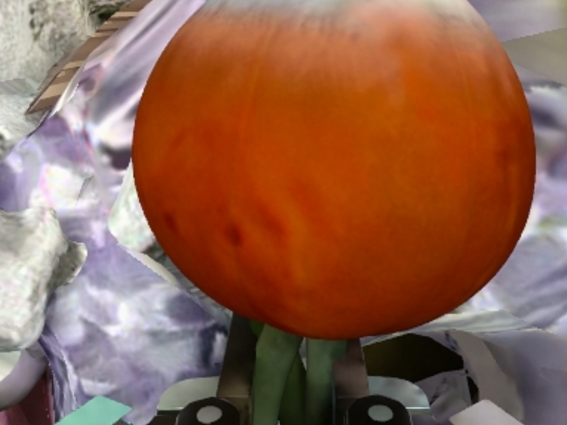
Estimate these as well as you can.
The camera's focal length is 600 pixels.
Operator: Say the depth of the surface at 444,400.
Robot: around 25.8 cm
Operator: Please tell me the depth of the orange-red toy vegetable at 259,178 as seen from the camera.
Robot: around 9.8 cm
Operator: Can you see whether the surface at 256,347 or the surface at 391,301 is farther from the camera?
Robot: the surface at 256,347
Operator: Judging from the image, how far is the surface at 256,347 from the orange-red toy vegetable at 259,178?
Robot: around 5.2 cm
Operator: In the actual world, the surface at 54,264 is how far from the surface at 471,102?
Robot: around 10.7 cm
Operator: Estimate the camera's range to the surface at 471,102.
Robot: around 9.6 cm
